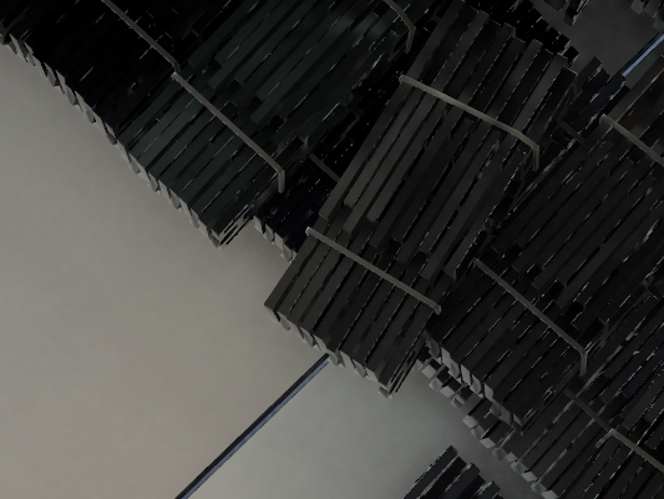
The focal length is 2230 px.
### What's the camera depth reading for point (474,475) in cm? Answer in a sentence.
Relative to the camera, point (474,475) sits at a depth of 76.2 cm.

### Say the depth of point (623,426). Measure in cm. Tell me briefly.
The camera's distance to point (623,426) comes out to 72.5 cm.

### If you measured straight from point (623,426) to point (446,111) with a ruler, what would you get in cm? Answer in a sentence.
Taking depth into account, point (623,426) and point (446,111) are 11.8 cm apart.

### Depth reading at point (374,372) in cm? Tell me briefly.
Point (374,372) sits 72.4 cm from the camera.

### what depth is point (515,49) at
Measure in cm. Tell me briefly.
The distance between the lens and point (515,49) is 73.9 cm.

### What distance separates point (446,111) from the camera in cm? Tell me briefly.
The camera is separated from point (446,111) by 73.8 cm.

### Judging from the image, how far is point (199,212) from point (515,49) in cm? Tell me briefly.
The Euclidean distance from point (199,212) to point (515,49) measures 11.8 cm.

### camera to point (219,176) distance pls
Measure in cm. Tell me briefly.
The z-distance from the camera to point (219,176) is 73.4 cm.

